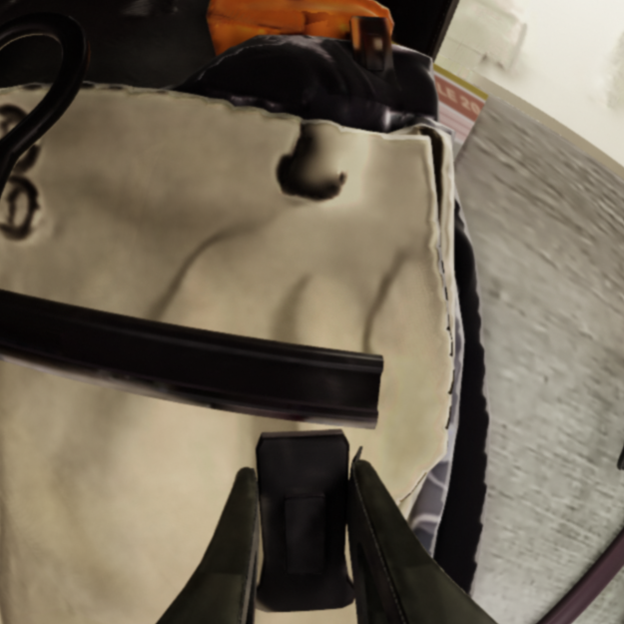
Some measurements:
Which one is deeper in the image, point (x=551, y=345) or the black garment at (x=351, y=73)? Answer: point (x=551, y=345)
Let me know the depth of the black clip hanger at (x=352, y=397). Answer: 0.125 metres
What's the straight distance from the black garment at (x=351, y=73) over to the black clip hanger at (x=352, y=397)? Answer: 0.157 metres
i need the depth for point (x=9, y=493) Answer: 0.184 metres
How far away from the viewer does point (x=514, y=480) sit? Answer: 0.238 metres
